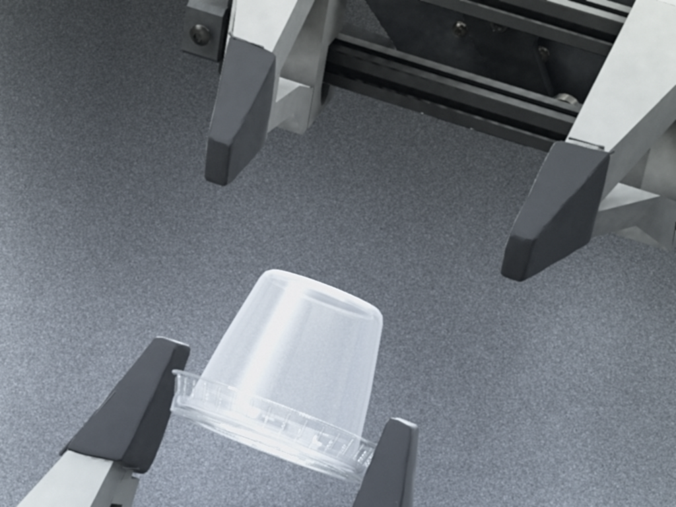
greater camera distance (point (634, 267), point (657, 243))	point (634, 267)
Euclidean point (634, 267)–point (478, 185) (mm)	62
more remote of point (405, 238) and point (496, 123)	point (405, 238)
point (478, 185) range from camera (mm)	860
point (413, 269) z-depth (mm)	843
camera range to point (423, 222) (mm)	853
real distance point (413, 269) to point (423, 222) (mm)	19
